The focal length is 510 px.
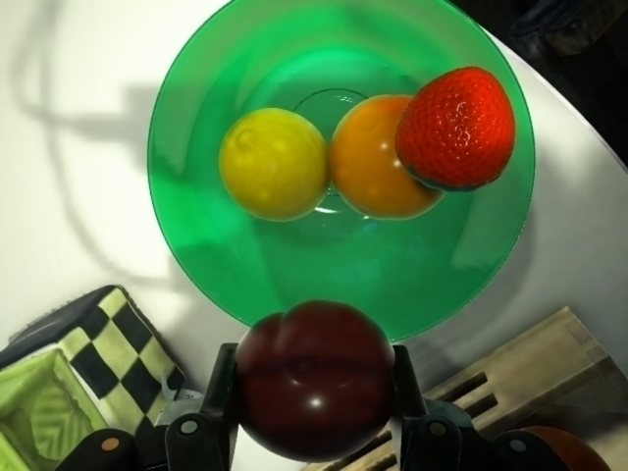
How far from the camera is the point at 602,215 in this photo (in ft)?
0.949

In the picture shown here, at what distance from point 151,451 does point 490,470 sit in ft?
0.275

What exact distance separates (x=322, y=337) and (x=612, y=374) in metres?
0.195

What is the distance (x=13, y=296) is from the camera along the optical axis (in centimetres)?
32.3

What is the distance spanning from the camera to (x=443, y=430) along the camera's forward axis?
0.129 meters

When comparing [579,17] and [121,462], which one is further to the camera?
[579,17]

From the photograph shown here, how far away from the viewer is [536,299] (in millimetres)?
310

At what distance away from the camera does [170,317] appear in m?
0.324

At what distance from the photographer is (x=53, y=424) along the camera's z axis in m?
0.226

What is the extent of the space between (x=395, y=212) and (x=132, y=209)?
0.513 feet

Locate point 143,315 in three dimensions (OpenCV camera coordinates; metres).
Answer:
(-0.107, 0.050, 0.324)

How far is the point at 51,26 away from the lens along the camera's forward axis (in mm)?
263

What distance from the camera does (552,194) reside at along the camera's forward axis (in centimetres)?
28.6

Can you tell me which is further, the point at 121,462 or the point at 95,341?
the point at 95,341

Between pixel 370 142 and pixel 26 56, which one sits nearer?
pixel 370 142

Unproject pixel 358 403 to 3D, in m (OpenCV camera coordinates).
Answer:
(0.013, 0.048, 0.147)

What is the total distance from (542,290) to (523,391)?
62mm

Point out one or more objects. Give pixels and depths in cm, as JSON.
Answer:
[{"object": "yellow lemon", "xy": [267, 169], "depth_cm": 22.3}, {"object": "dark fruit", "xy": [286, 360], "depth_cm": 14.8}, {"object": "red toy strawberry", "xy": [440, 119], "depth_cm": 18.5}]
